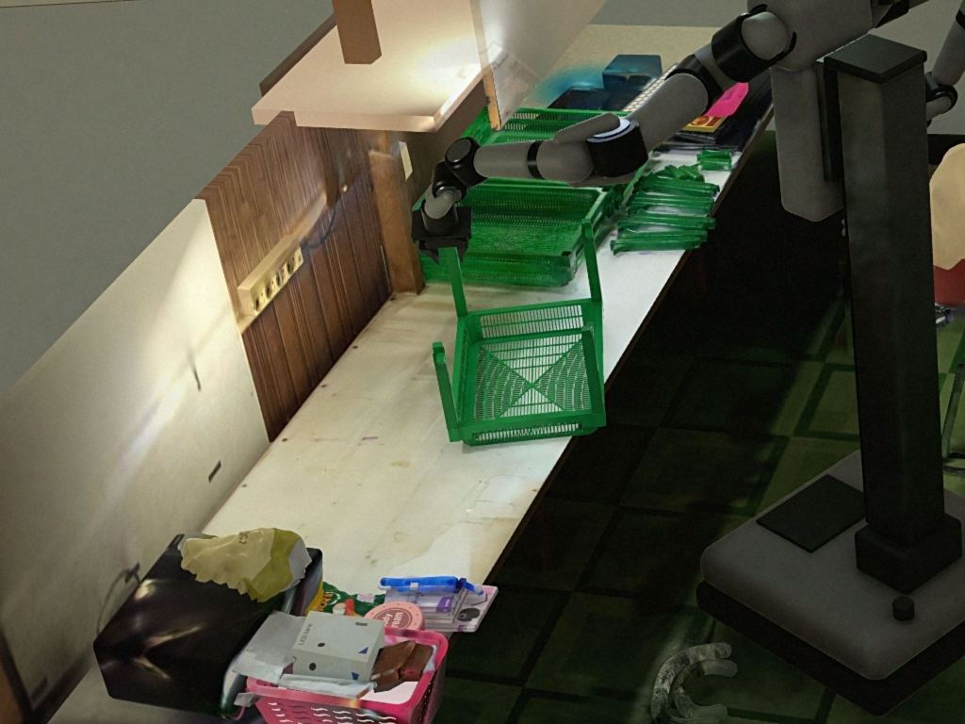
- Now find how far the yellow green snack bag at <275, 568> is from the green plastic basket at <464, 386>. Answer in centimetres. Just the number.
= 70
- How far from the camera would you say the yellow green snack bag at <275, 568> is in centimetres? Just the number.
= 310
- Tell me how long the yellow green snack bag at <275, 568> is, end to end. Answer in centimetres. Just the number.
= 19
